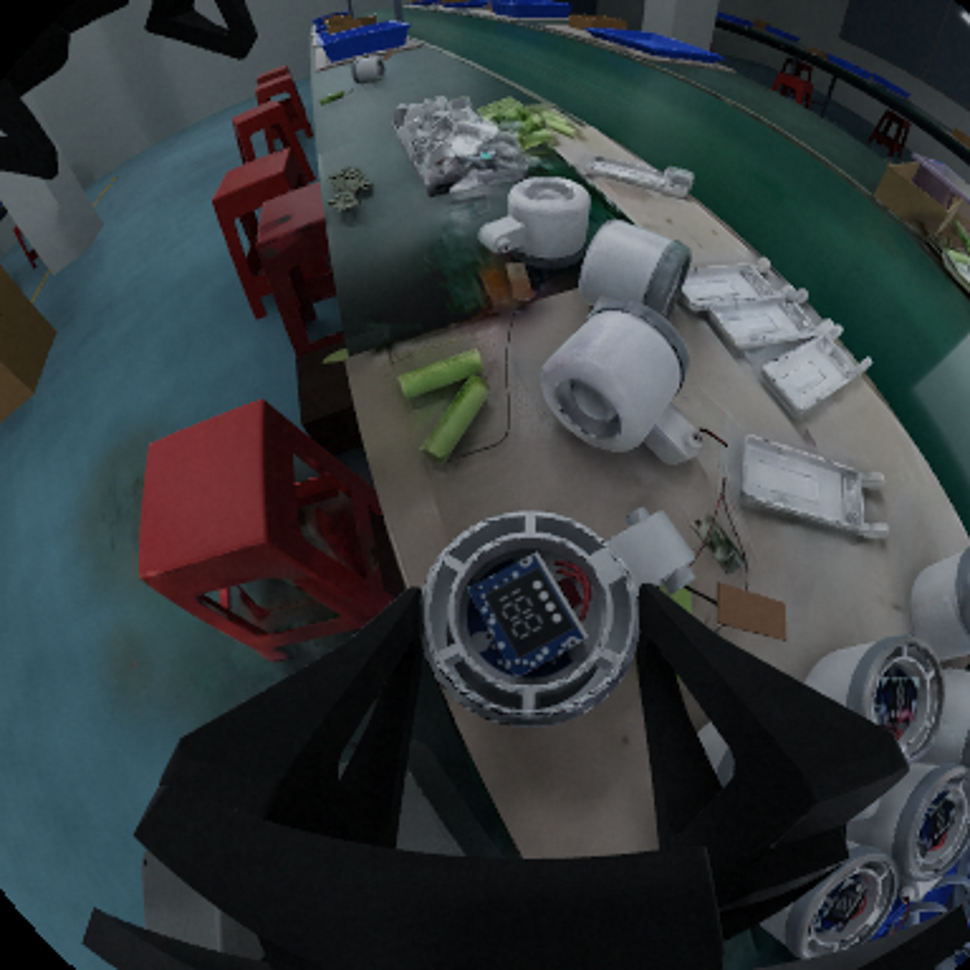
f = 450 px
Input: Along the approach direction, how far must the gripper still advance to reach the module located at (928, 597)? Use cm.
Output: 3.4 centimetres.
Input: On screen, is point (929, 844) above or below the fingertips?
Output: Below.
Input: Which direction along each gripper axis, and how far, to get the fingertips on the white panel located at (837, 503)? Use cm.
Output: 17.9 centimetres right, 2.8 centimetres down, 9.7 centimetres forward.
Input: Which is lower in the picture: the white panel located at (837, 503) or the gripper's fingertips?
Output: The gripper's fingertips.
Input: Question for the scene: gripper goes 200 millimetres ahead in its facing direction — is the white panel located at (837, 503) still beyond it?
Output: No.
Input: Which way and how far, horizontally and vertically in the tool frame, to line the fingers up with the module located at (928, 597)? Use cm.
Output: 22.2 centimetres right, 5.1 centimetres down.
